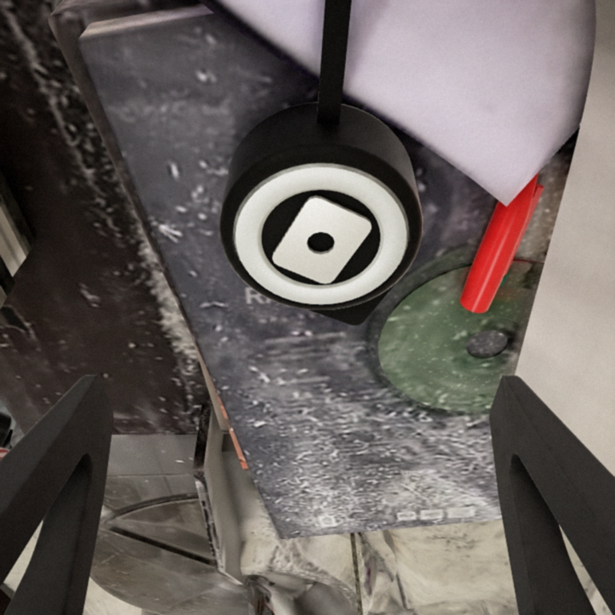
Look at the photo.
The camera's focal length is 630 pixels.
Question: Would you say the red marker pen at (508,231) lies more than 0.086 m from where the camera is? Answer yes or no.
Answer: Yes.

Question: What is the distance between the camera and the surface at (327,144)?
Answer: 0.159 m.

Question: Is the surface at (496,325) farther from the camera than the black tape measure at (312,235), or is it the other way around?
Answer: The surface at (496,325).

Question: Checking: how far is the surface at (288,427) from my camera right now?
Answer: 0.286 m.

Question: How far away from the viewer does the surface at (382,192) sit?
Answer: 0.165 m.

